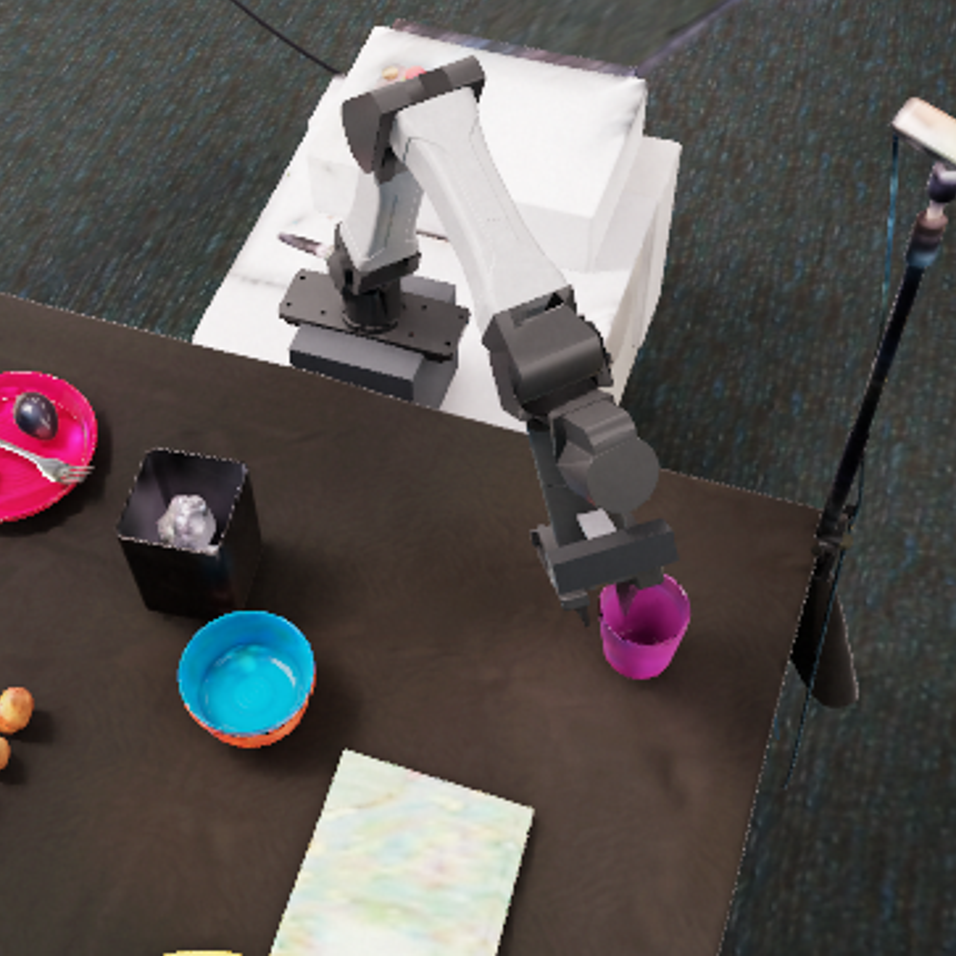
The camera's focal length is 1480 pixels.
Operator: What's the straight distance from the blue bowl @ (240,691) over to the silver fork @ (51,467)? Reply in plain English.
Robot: I'd say 0.3 metres.
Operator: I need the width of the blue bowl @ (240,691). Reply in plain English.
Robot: Around 0.1 metres, I'd say.
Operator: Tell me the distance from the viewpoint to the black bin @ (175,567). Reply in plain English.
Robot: Estimated at 1.3 metres.
